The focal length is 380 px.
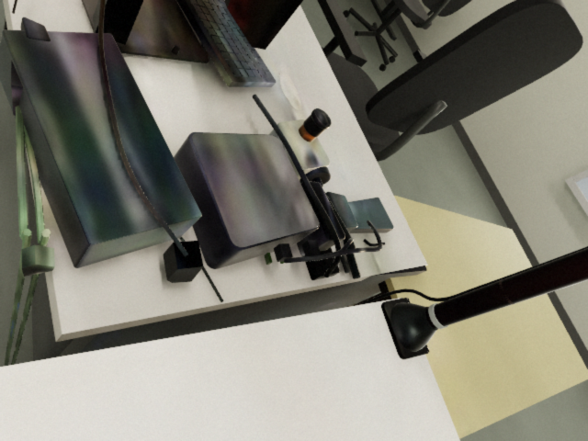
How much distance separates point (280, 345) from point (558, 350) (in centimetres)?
93.5

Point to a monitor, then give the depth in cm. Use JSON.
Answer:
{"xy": [158, 25], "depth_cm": 54.0}

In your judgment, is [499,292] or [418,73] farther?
[418,73]

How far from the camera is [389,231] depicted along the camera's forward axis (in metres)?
0.663

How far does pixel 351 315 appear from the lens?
1.522 ft

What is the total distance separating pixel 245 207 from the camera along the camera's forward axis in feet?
1.353

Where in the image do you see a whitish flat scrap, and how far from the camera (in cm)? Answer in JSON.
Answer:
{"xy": [287, 91], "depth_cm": 68.5}

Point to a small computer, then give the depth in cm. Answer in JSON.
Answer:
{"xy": [222, 166], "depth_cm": 42.0}

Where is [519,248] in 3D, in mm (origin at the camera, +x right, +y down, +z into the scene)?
(690, 86, 1162)

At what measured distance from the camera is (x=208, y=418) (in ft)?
0.996

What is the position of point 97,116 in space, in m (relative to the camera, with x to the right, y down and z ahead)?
(-0.182, -0.097, 0.353)

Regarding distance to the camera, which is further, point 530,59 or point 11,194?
point 530,59

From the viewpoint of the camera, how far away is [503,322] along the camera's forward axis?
2.808 ft

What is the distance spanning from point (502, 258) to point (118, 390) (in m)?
1.026

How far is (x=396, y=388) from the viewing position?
0.453m

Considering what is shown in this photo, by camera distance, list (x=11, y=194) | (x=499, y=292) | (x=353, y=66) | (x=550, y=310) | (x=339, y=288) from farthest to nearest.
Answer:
(x=353, y=66) > (x=550, y=310) > (x=11, y=194) > (x=339, y=288) > (x=499, y=292)

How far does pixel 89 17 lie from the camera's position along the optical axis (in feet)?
1.525

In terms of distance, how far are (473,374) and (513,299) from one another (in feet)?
1.118

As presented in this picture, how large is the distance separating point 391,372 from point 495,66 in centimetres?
98.9

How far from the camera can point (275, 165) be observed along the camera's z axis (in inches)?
18.82

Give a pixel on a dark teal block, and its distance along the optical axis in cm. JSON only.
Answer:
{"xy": [360, 214], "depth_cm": 61.3}

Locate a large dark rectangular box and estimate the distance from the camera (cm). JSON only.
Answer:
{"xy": [44, 81], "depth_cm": 33.5}
